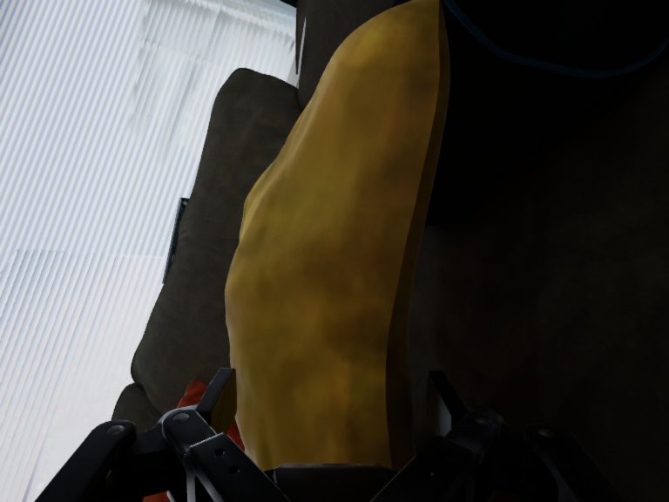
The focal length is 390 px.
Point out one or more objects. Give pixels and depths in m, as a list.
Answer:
- yellow pillow (307,287): 0.192 m

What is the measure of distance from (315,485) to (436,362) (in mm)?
394

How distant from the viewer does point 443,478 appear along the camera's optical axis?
0.318ft

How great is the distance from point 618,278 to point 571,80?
0.11 meters

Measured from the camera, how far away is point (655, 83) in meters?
0.20

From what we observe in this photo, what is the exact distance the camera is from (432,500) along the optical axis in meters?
0.09

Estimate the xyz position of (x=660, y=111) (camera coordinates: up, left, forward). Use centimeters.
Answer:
(6.9, -16.0, 19.0)

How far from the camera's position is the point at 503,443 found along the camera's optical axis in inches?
4.93

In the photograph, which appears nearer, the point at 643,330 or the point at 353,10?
the point at 643,330

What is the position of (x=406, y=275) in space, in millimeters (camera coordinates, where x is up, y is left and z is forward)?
(-10, -29, 159)

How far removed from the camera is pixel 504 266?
313 mm

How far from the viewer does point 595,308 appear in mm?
202

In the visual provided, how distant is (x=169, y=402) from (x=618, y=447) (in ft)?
2.21

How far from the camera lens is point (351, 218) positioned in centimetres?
16.4

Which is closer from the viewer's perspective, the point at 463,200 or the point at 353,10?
the point at 463,200

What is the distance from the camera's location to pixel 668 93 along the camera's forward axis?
190mm

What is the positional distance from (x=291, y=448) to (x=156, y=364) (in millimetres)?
597
